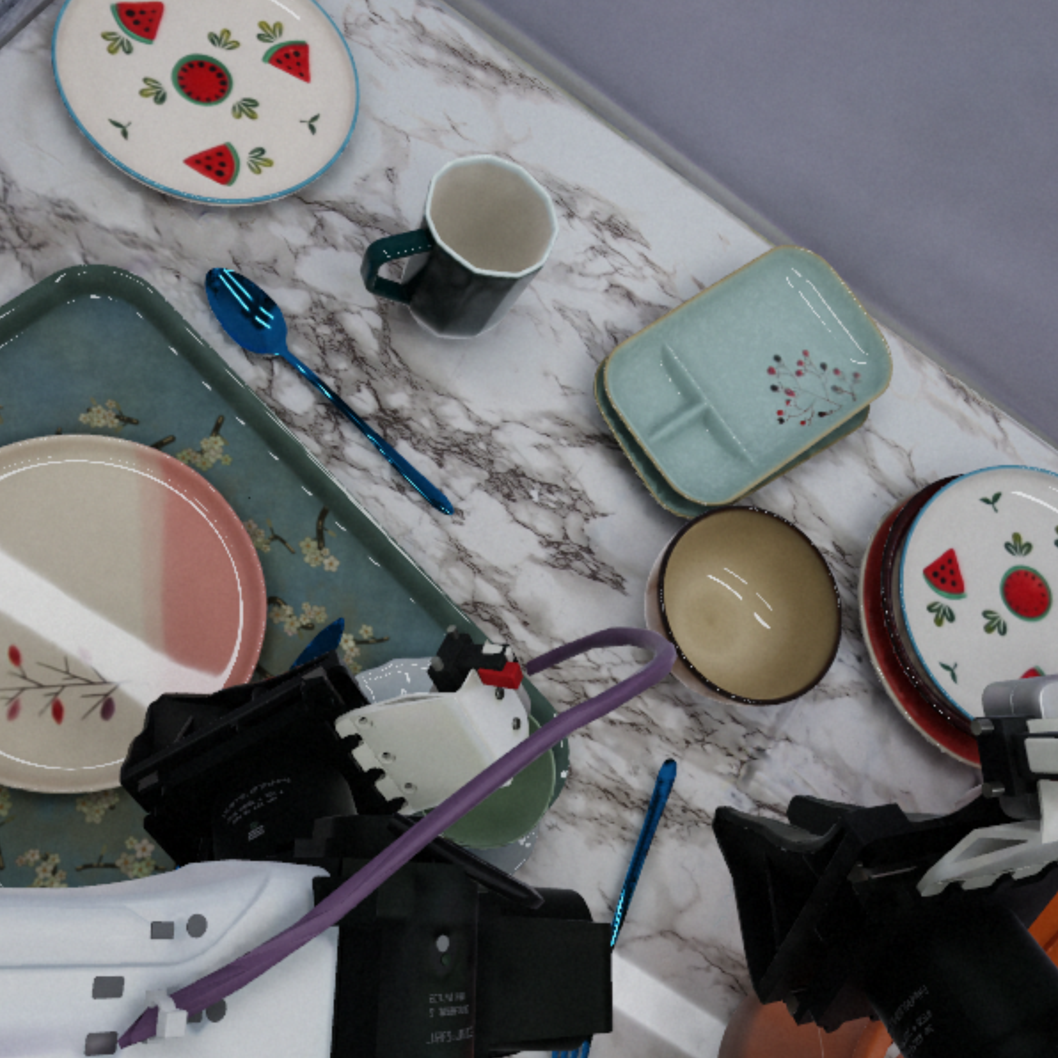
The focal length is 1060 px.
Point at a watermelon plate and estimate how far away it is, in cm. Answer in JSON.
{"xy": [183, 31], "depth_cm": 74.5}
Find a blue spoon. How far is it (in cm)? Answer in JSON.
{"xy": [261, 323], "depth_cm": 70.4}
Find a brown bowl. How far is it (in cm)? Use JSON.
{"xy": [750, 607], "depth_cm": 73.3}
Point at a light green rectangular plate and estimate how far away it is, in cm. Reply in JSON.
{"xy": [702, 414], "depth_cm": 75.4}
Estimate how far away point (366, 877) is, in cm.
25.0
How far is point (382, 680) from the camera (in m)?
0.633
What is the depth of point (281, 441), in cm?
67.1
